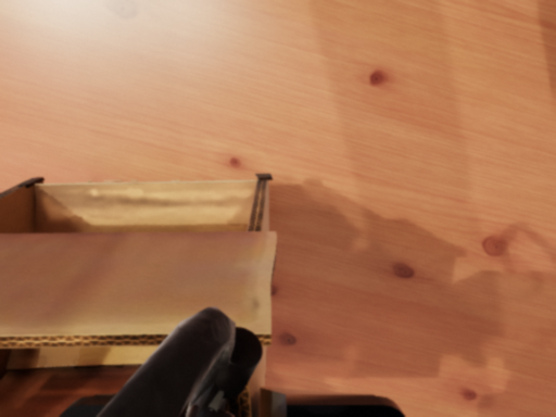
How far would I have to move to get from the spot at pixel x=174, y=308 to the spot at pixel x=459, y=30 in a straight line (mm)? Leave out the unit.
290

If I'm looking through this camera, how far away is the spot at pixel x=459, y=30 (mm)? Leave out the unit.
315

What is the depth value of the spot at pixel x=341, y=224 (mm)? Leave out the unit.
361

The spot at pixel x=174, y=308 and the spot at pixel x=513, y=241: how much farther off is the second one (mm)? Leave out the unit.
238

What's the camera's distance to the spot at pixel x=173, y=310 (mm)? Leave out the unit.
127

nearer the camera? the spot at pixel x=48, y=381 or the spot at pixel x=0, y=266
spot at pixel x=0, y=266

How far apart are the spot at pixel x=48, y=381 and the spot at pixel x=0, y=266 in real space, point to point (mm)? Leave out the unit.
113

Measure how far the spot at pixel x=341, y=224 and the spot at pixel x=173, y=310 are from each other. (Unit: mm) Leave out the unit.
248

